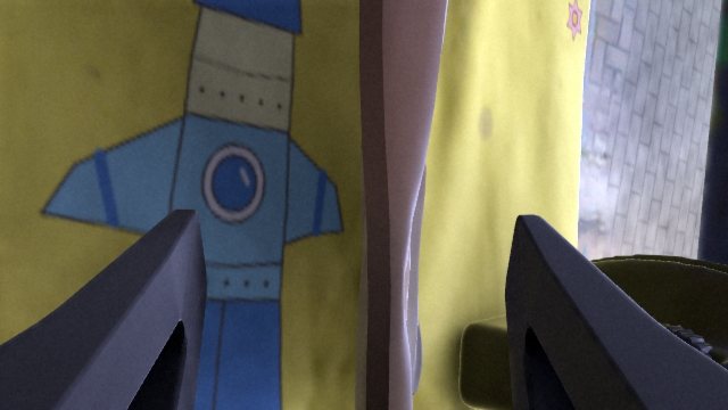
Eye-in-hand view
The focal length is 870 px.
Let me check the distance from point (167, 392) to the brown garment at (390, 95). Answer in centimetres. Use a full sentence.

Going straight from point (167, 392) to the brown garment at (390, 95) covers 4.7 cm.

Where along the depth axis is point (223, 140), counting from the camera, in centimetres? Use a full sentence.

Point (223, 140) appears at a camera distance of 33.2 cm.

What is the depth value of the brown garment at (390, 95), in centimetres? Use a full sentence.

In this image, the depth of the brown garment at (390, 95) is roughly 11.5 cm.

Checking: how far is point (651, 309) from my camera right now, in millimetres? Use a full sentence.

In this image, the depth of point (651, 309) is roughly 423 mm.

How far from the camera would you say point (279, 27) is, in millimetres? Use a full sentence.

In camera coordinates, point (279, 27) has a depth of 349 mm.

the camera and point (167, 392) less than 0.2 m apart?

yes

